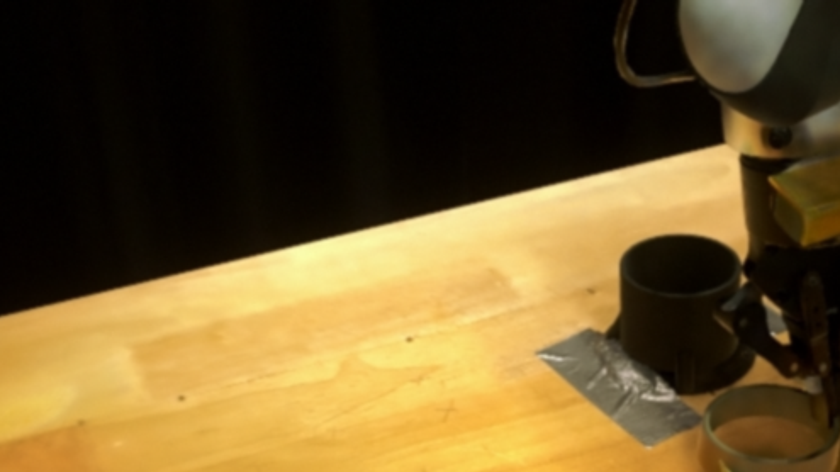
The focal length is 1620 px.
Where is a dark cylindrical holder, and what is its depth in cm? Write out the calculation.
Location: (652, 338)
Endpoints: (598, 409), (738, 255)
Size in the image = sqrt((738 - 598)^2 + (409 - 255)^2) = 208 px
Real size ≈ 13.8 cm
Distance from the camera = focal length * real size / size in the image = 1620 * 13.8 / 208 = 107.5 cm
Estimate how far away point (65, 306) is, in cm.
115.7
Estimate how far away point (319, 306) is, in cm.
115.0
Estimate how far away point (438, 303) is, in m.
1.151
